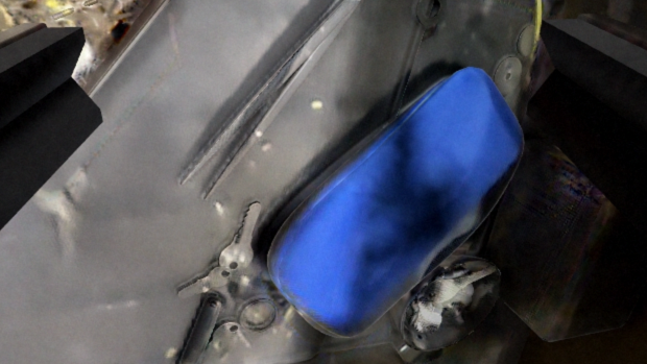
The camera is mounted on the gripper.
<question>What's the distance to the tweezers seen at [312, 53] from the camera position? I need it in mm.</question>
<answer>264 millimeters.</answer>
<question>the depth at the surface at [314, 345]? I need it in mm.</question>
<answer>360 millimeters.</answer>
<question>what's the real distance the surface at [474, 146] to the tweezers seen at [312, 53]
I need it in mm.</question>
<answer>101 millimeters.</answer>
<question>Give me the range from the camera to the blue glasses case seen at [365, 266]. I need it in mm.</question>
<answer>297 millimeters.</answer>
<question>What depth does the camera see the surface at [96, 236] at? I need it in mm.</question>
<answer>269 millimeters.</answer>
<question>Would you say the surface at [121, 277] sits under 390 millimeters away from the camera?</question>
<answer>Yep.</answer>
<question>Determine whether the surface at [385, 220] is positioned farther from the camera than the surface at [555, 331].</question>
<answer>Nope.</answer>
